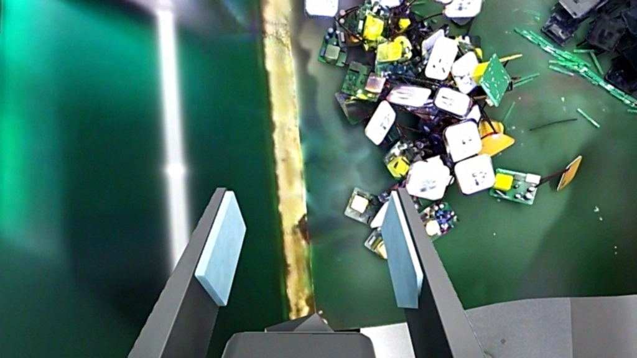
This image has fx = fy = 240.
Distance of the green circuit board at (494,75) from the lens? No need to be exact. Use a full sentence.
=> The green circuit board at (494,75) lies at roughly 27 centimetres from the camera.
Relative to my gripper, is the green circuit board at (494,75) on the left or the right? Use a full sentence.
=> For alignment with the green circuit board at (494,75), the direction of travel is right.
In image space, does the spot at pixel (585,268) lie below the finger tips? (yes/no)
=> Yes.
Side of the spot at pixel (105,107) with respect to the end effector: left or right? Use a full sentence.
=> Relative to the end effector, the spot at pixel (105,107) falls on the left.
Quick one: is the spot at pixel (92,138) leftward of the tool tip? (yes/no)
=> Yes
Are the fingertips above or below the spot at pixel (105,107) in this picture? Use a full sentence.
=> In the picture, the fingertips are below the spot at pixel (105,107).
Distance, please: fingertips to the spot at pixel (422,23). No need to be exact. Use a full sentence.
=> The straight-line distance between the gripper tips and the spot at pixel (422,23) is 36 centimetres.
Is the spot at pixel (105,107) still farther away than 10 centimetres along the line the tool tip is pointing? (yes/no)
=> Yes
